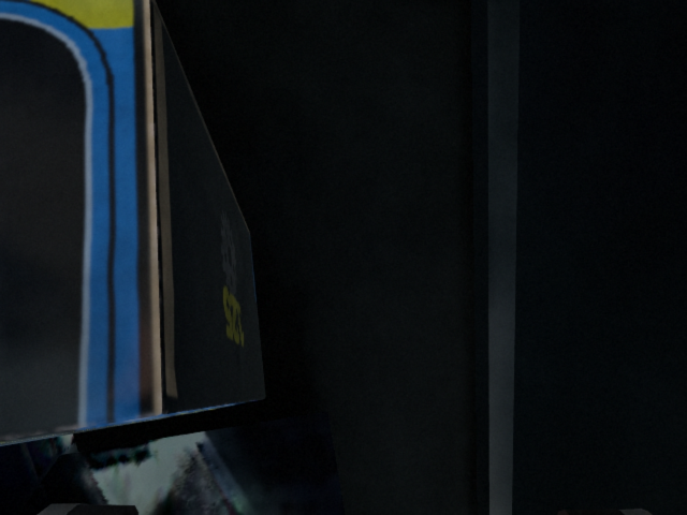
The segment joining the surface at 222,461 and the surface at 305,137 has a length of 20.7 centimetres.
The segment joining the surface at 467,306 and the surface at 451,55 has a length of 18.2 centimetres.
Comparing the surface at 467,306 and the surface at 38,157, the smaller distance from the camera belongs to the surface at 38,157.
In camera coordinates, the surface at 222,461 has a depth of 25.6 centimetres.
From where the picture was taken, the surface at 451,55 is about 29.2 centimetres away.
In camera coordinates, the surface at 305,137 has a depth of 29.4 centimetres.
